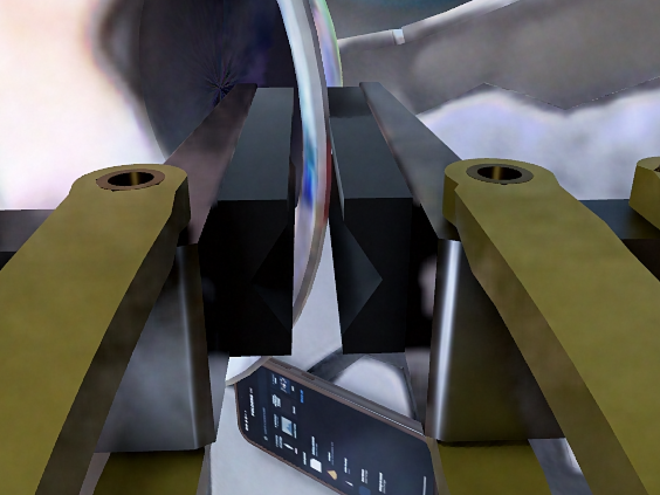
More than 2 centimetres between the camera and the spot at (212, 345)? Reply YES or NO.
YES
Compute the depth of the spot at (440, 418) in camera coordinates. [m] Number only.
0.062
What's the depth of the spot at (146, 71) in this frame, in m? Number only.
0.197
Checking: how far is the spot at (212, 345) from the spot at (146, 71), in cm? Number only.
15.8
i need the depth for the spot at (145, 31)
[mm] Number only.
190
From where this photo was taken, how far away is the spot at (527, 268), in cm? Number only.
3.9
